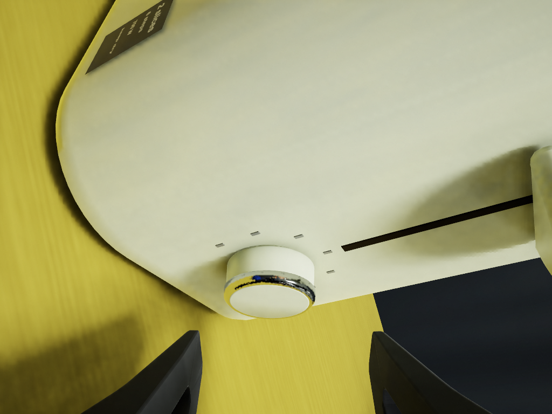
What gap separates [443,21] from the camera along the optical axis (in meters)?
0.072

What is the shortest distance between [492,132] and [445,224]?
3.2cm

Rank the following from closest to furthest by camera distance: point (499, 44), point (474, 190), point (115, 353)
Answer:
point (499, 44)
point (474, 190)
point (115, 353)

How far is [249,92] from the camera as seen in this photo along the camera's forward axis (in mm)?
87

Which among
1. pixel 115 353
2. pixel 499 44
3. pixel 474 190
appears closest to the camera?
pixel 499 44

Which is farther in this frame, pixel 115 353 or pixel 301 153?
pixel 115 353

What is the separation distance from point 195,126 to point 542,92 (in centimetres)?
7.2

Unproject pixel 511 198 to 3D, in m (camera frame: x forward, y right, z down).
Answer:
(0.097, 0.058, -0.002)

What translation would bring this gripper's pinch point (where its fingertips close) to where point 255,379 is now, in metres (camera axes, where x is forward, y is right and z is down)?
(0.073, -0.012, 0.041)

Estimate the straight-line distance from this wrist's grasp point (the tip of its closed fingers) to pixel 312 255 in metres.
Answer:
0.028

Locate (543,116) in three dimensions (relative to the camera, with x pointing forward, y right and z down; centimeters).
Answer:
(7.7, 5.2, -1.8)

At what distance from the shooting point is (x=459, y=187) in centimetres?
9.4

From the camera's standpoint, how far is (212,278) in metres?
0.132

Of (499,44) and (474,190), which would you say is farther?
(474,190)

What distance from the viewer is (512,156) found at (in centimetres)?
8.6

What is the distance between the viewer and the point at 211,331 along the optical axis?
165mm

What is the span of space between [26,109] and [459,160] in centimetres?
12.0

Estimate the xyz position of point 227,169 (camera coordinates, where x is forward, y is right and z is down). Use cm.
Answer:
(9.5, -1.2, -0.9)

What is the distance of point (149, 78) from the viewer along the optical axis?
0.322 feet

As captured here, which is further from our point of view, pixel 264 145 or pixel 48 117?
pixel 48 117

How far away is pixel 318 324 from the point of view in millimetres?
271

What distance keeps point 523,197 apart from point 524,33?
1.69 inches

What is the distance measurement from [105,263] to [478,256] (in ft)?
0.383

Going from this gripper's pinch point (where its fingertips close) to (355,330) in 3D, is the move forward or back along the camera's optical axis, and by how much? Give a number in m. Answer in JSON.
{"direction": "forward", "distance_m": 0.230}

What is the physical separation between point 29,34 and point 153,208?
0.075 m

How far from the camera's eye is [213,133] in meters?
0.092

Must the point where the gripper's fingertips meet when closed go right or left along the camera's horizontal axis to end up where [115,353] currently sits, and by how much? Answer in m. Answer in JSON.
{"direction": "left", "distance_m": 0.052}
